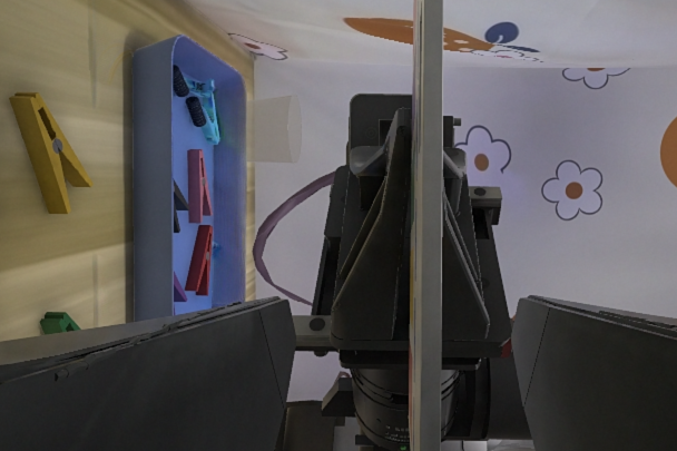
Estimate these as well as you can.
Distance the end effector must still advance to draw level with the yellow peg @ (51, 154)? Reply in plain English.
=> That'd be 19.7 centimetres.
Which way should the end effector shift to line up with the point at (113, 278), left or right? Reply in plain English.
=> Left, judging by the image.
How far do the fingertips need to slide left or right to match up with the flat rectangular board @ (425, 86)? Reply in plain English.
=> Something like 0.4 centimetres right.
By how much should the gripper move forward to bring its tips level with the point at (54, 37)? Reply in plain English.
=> Approximately 25.6 centimetres.
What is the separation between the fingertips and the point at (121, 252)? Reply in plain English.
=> I'd put it at 37.8 centimetres.
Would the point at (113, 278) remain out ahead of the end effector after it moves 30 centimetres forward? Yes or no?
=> no
